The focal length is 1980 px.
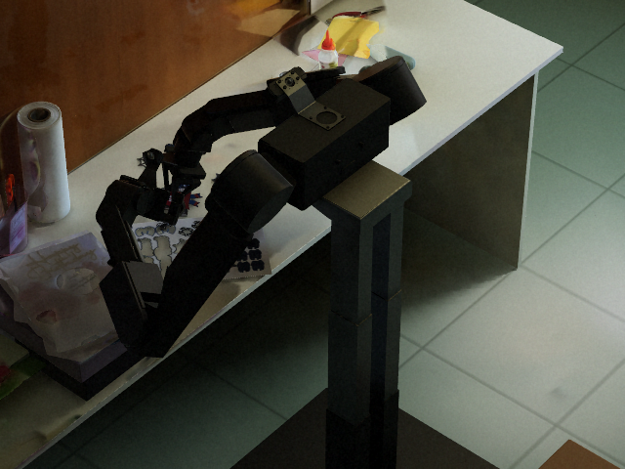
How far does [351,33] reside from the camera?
4887mm

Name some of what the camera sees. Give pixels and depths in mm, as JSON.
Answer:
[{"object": "green card", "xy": [31, 363], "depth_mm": 3950}, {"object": "white roll", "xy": [43, 135], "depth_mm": 4201}]

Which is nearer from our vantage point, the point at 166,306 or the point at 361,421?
the point at 166,306

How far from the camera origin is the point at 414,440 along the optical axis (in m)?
4.531

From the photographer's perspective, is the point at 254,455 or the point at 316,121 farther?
the point at 254,455

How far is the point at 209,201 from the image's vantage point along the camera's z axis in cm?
367.2

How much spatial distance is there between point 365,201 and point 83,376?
2.200ft

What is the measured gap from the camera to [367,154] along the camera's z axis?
3814 mm

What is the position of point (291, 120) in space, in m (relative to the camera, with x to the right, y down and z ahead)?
(-0.040, -0.215, 3.739)

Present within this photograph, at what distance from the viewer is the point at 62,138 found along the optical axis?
13.958 feet

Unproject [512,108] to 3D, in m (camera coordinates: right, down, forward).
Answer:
(0.508, -0.319, 5.040)

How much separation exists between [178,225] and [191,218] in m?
0.037

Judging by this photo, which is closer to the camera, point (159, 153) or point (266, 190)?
point (266, 190)

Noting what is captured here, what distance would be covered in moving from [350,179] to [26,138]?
0.805 metres

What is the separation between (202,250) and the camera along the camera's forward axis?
12.114 ft

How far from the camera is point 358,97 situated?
12.448 feet

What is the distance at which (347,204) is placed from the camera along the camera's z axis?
3733mm

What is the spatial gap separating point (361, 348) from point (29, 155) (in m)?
0.858
